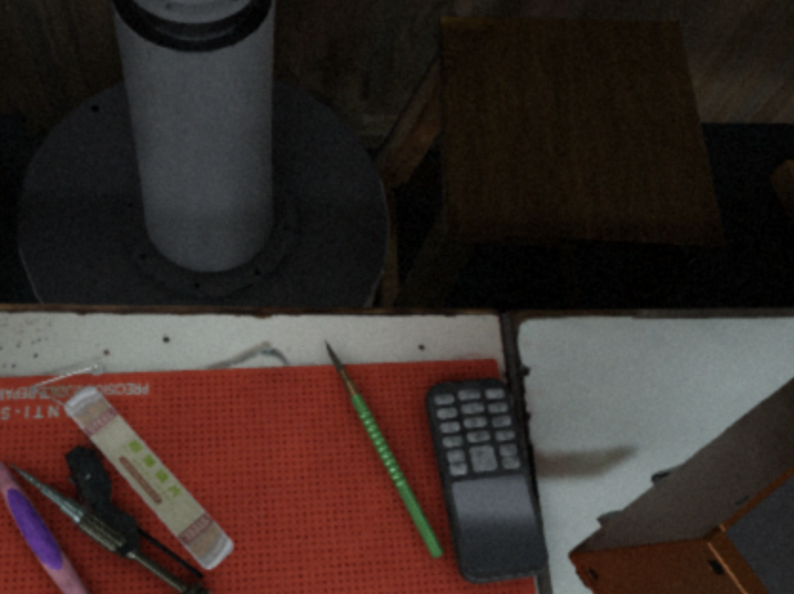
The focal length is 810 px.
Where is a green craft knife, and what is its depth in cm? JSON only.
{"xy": [363, 408], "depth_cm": 44.6}
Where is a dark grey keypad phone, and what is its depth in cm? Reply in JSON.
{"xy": [485, 414], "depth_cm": 44.7}
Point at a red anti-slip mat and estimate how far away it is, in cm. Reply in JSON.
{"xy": [297, 488], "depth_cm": 43.3}
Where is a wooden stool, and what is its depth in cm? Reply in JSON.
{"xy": [591, 166], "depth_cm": 102.7}
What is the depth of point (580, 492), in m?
0.451
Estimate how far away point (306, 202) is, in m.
1.217
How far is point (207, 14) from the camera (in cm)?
74.8
